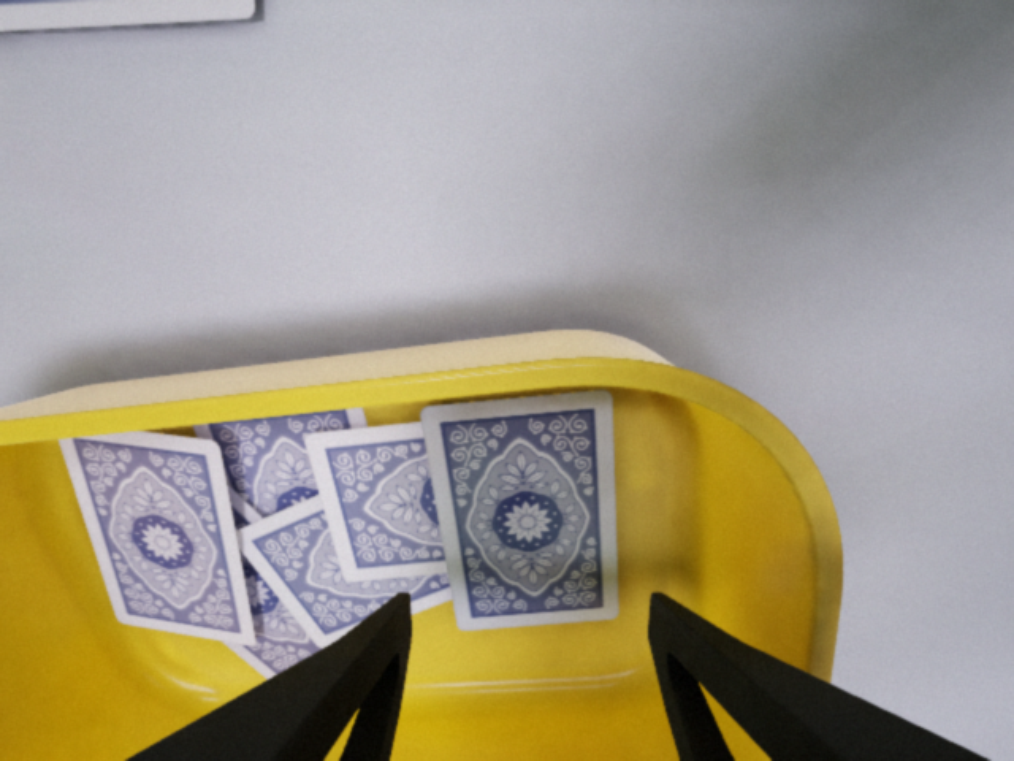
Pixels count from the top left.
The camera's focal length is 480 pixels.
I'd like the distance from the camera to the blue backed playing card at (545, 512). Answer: 6.1 in
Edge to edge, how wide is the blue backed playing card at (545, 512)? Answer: 2.2 in
